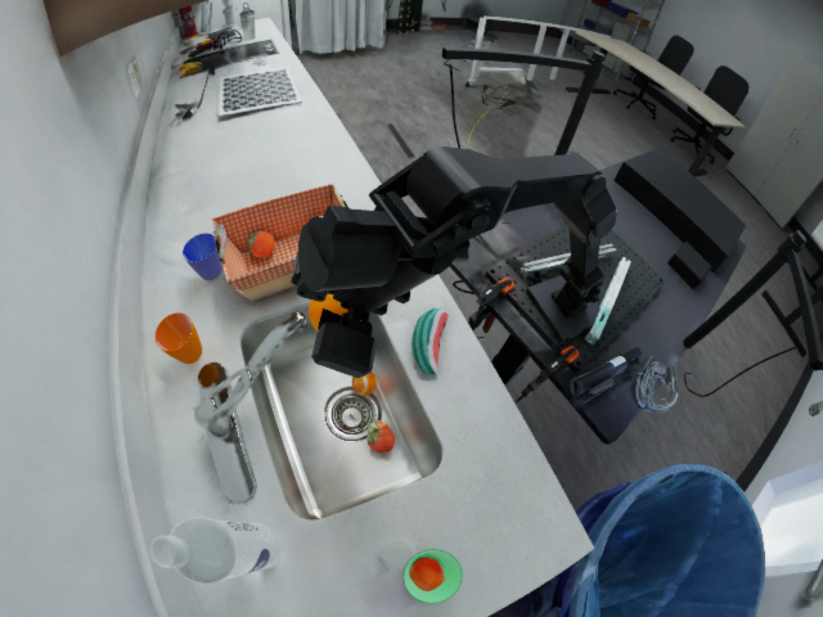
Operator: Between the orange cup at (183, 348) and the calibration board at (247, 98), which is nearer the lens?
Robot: the orange cup
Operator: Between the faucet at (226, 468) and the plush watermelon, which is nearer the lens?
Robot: the faucet
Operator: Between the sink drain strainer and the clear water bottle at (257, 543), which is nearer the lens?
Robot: the clear water bottle
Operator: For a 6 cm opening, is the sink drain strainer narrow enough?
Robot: no
